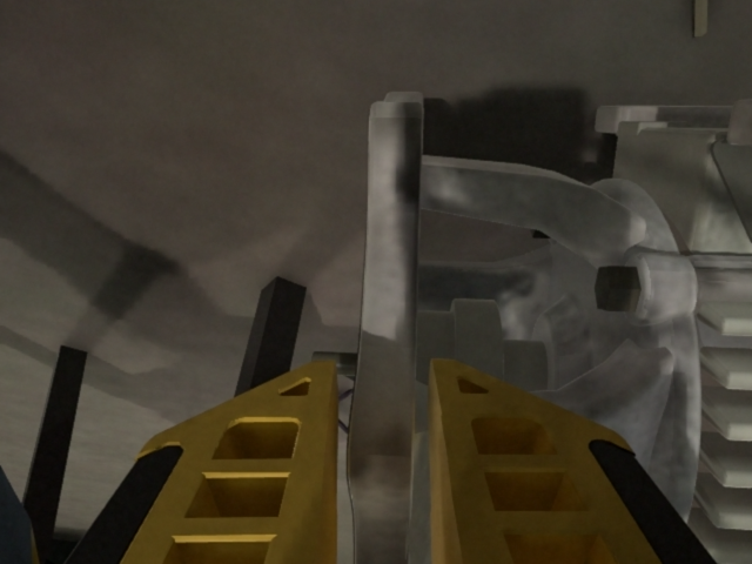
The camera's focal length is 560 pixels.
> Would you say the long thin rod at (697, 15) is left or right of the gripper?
Should be right.
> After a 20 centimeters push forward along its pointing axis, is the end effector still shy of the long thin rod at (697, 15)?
No
